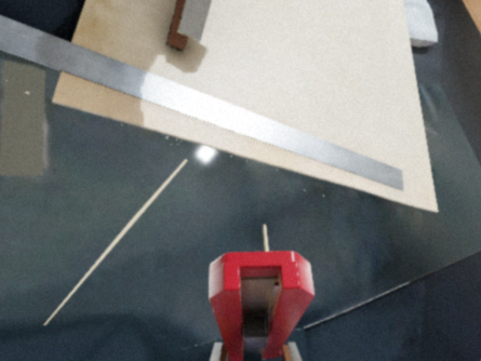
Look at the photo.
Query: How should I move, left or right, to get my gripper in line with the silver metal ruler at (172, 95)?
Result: left
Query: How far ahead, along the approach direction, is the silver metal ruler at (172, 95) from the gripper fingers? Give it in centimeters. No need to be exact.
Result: 13 centimeters along the approach axis.
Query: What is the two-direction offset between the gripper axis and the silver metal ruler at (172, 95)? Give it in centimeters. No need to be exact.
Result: You'd move 7 centimeters left and 16 centimeters up.
